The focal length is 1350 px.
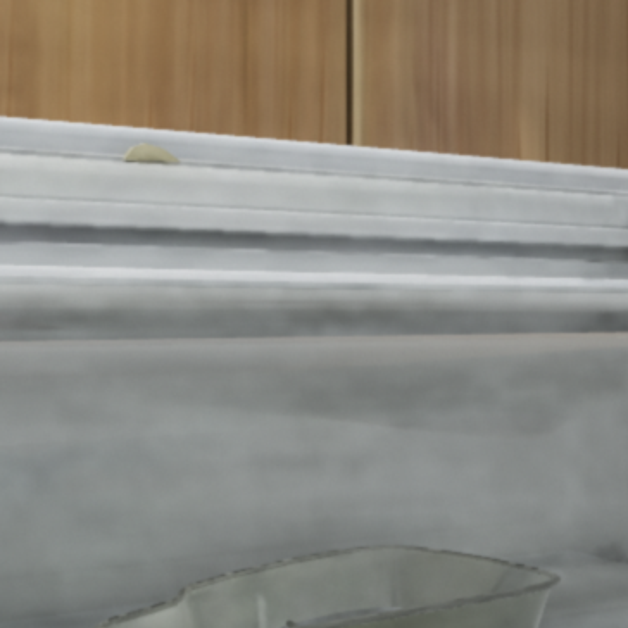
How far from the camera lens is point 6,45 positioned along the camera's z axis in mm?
574

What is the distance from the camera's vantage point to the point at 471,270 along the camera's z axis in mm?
511

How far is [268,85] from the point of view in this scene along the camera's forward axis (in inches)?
25.34

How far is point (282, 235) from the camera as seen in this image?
459 mm

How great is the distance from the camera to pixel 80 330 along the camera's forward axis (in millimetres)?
415

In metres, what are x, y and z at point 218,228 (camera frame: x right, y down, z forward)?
(-0.031, -0.028, 0.433)

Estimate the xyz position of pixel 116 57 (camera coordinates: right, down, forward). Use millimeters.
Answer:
(-89, -115, 602)

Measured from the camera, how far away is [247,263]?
45.4 centimetres

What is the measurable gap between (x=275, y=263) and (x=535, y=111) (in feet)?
1.040

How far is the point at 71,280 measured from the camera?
0.311m

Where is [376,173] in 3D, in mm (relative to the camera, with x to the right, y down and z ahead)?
(23, -51, 485)

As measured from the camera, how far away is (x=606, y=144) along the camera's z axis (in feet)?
2.495

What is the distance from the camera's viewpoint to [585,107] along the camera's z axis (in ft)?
2.468
